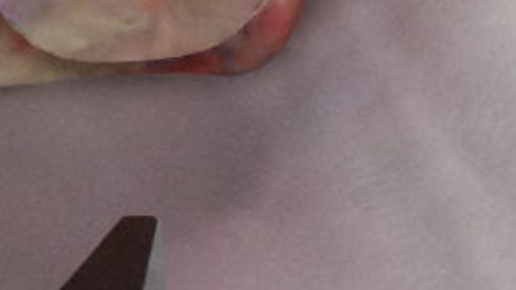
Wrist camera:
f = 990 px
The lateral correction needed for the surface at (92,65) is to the left.
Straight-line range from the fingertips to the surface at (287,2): 31.7 centimeters.
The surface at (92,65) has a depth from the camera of 39.8 centimeters.
